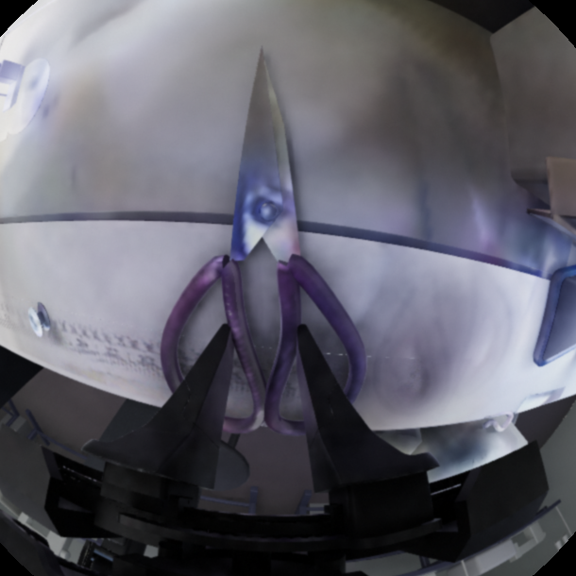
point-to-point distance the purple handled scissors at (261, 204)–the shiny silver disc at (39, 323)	16 centimeters
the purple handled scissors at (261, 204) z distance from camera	10 centimeters
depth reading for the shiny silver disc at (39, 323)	11 centimeters
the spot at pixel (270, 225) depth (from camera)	10 centimeters
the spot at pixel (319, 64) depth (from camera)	8 centimeters
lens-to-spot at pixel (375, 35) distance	7 centimeters
